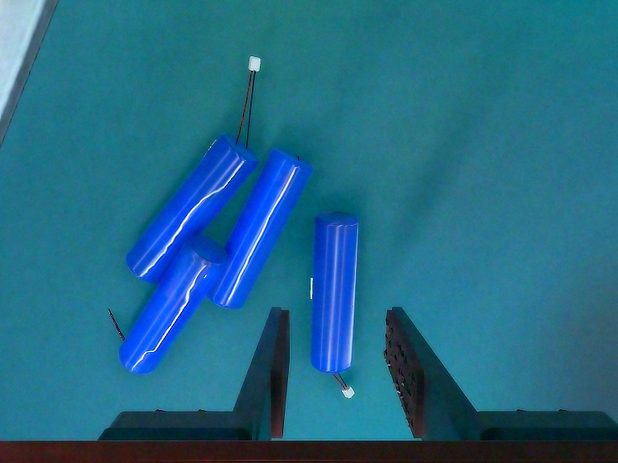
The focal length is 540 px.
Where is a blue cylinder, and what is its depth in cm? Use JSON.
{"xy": [326, 334], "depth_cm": 22.2}
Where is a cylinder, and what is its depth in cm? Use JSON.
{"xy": [199, 193], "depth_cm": 20.3}
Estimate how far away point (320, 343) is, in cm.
22.4
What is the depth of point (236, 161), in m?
0.199
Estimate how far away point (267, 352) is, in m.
0.150
